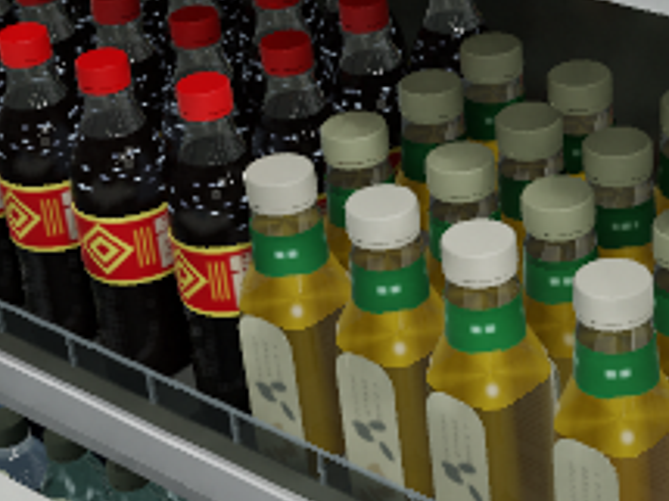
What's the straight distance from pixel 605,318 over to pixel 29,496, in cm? 30.3 centimeters.
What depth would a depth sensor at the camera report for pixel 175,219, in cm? 106.6 centimeters.
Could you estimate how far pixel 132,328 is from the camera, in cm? 114.5 centimeters.
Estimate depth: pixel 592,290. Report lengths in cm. 86.8 centimeters.
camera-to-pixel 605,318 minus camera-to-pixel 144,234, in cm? -24.6 centimeters.
